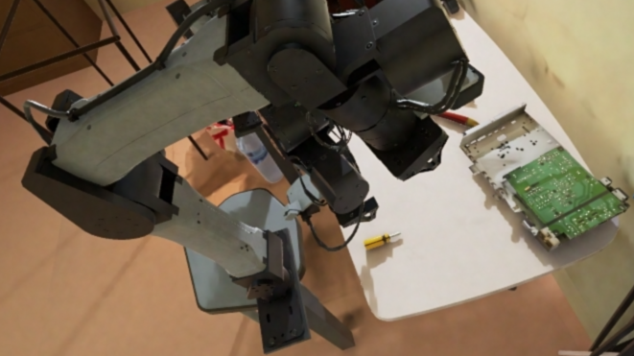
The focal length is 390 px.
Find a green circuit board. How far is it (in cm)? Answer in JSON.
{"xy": [566, 200], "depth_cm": 65.0}
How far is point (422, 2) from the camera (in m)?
0.267
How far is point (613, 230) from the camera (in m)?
0.661
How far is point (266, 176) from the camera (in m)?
1.537
